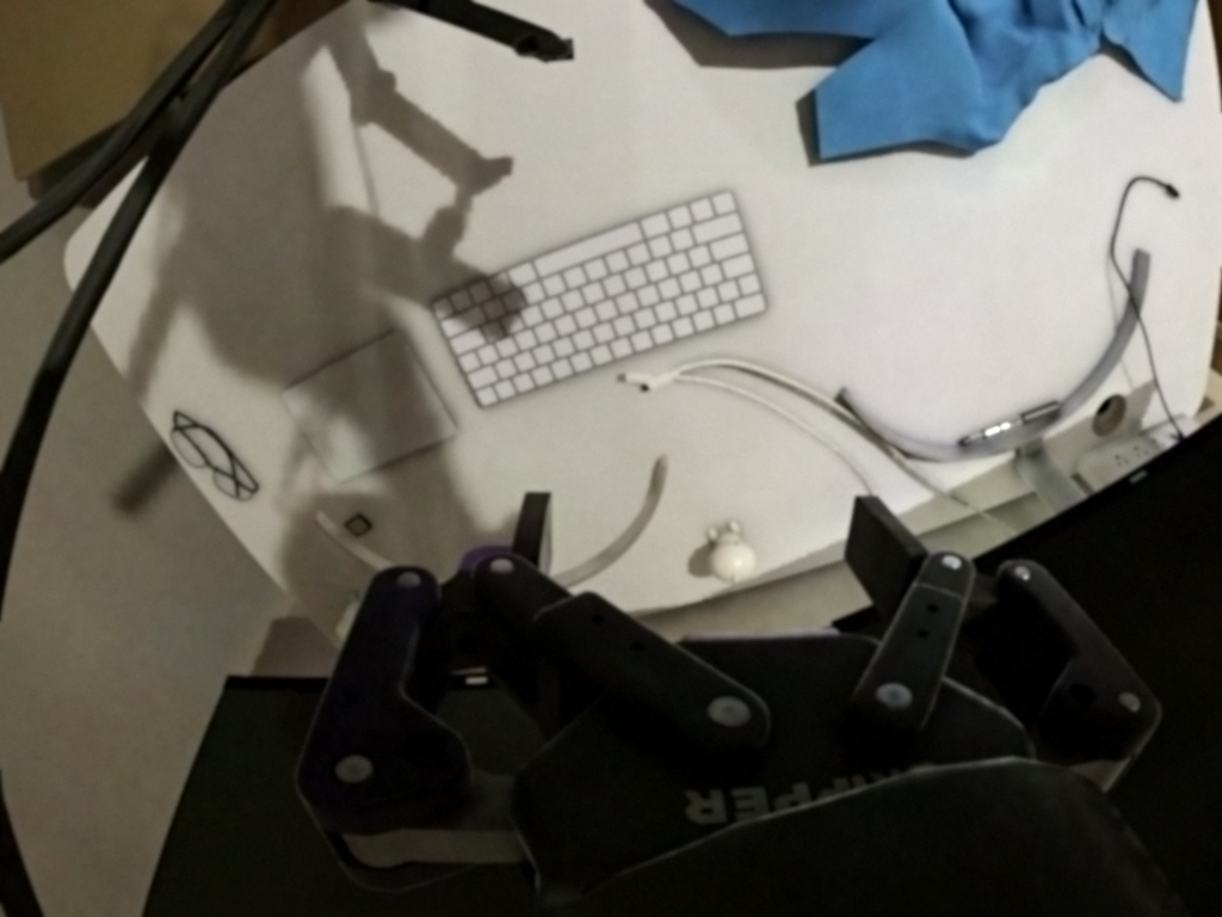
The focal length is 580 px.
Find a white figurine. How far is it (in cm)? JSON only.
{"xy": [723, 560], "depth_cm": 59.2}
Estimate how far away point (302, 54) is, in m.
0.357
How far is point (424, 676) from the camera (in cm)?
11.0
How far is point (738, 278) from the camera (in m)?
0.472
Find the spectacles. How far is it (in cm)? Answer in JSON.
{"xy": [184, 447], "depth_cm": 56.4}
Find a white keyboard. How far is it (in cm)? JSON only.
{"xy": [648, 254], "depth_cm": 46.2}
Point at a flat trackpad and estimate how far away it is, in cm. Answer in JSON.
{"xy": [353, 424], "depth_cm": 54.9}
